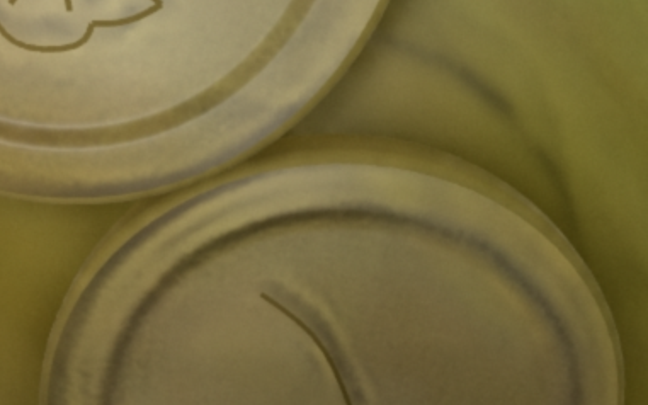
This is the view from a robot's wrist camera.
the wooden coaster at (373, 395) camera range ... 112 mm.
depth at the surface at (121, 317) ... 105 mm.
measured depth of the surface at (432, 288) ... 107 mm.
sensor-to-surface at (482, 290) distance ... 107 mm.
